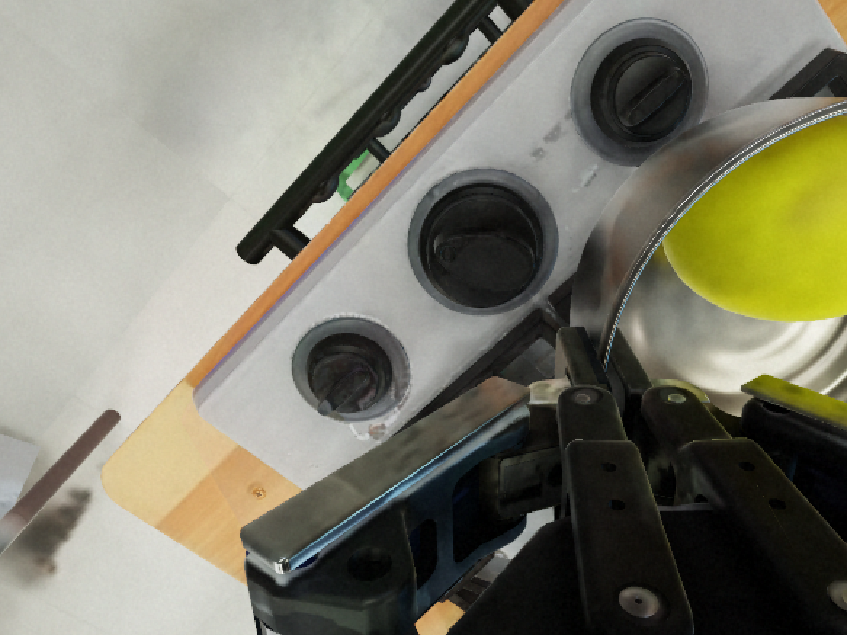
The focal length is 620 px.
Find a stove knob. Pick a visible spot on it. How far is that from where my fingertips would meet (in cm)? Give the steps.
Where the fingertips would meet: at (587, 356), depth ≈ 17.2 cm
Stove knob: at (478, 228), depth ≈ 23.1 cm
Forward = object depth - fingertip depth = 23.1 - 17.2 = 5.9 cm
Right of the fingertips ≈ -3.1 cm
Down from the fingertips ≈ -4.5 cm
Distance = sqrt(forward^2 + right^2 + down^2) = sqrt(5.9^2 + (-3.1)^2 + (-4.5)^2) = 8.0 cm
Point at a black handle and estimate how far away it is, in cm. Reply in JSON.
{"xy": [353, 137], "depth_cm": 30.1}
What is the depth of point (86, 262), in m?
0.843
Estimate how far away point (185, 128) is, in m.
0.779
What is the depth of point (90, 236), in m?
0.829
